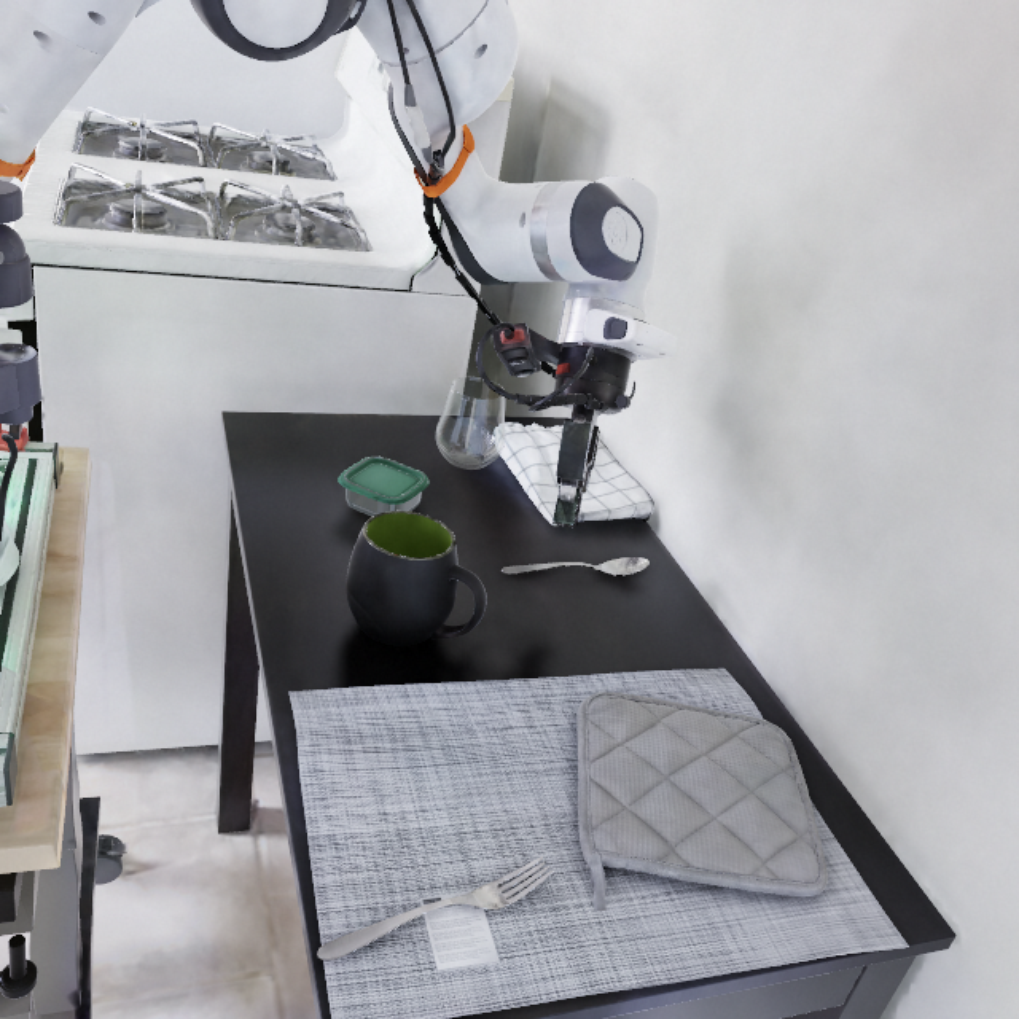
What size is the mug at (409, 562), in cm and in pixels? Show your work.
Real size ≈ 12.9 cm
Edge pixels: (400, 511), (424, 641)
Size in pixels = √((424 − 400)² + (641 − 511)²) = 132 px
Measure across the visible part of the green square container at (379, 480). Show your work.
Real size ≈ 9.6 cm
Edge pixels: (343, 472), (418, 503)
Size in pixels = √((418 − 343)² + (503 − 472)²) = 81 px
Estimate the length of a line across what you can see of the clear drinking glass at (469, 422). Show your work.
Real size ≈ 12.2 cm
Edge pixels: (469, 375), (469, 469)
Size in pixels = 469 − 375 = 94 px
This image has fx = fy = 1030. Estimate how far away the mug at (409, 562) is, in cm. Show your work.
Depth = focal length × real size ÷ size in pixels = 1030 × 12.9 ÷ 132 = 100.7 cm
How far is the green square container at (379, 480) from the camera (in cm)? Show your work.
Depth = focal length × real size ÷ size in pixels = 1030 × 9.6 ÷ 81 = 122.1 cm
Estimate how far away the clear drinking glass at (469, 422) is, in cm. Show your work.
Depth = focal length × real size ÷ size in pixels = 1030 × 12.2 ÷ 94 = 133.7 cm
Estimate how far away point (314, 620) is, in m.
1.021
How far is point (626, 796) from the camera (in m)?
0.866
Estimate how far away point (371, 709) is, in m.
0.921
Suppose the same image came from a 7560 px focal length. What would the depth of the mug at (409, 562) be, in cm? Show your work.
Depth = focal length × real size ÷ size in pixels = 7560 × 12.9 ÷ 132 = 738.8 cm
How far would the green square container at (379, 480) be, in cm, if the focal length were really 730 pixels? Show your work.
Depth = focal length × real size ÷ size in pixels = 730 × 9.6 ÷ 81 = 86.5 cm
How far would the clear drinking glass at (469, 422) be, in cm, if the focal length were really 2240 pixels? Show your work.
Depth = focal length × real size ÷ size in pixels = 2240 × 12.2 ÷ 94 = 290.7 cm
